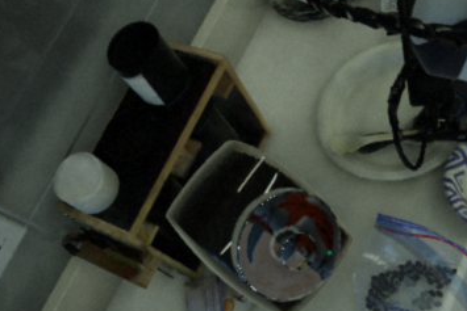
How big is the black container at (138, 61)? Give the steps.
Physical size ≈ 10.9 cm
Endpoints: (122, 27), (179, 103)
Apparent size = √((179 - 122)² + (103 - 27)²) = 95 px
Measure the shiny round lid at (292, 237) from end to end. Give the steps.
Physical size ≈ 12.8 cm
Endpoints: (245, 284), (326, 204)
Apparent size = √((326 - 245)² + (284 - 204)²) = 114 px
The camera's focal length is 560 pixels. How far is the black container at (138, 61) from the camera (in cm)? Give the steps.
Depth = focal length · physical size / apparent size = 560 · 10.9 / 95 = 64.3 cm
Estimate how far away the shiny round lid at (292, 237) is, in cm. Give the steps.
Depth = focal length · physical size / apparent size = 560 · 12.8 / 114 = 62.9 cm
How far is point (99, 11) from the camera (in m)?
0.680
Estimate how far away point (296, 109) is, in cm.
87.1
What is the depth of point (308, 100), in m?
0.870
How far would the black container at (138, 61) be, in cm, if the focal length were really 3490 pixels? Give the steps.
Depth = focal length · physical size / apparent size = 3490 · 10.9 / 95 = 400.4 cm
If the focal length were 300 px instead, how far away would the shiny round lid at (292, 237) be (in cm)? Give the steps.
Depth = focal length · physical size / apparent size = 300 · 12.8 / 114 = 33.7 cm
